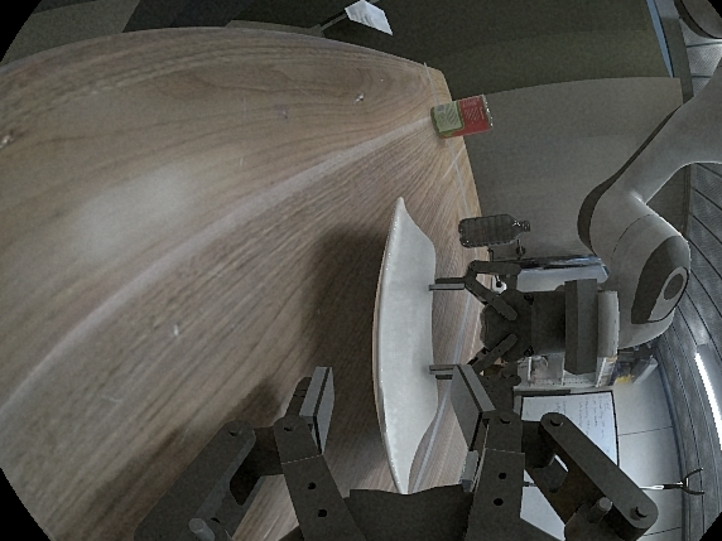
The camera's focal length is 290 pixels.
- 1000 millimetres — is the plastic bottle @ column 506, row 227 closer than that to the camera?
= yes
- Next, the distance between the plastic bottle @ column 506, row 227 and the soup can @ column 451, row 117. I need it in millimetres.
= 215
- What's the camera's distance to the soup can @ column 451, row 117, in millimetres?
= 437
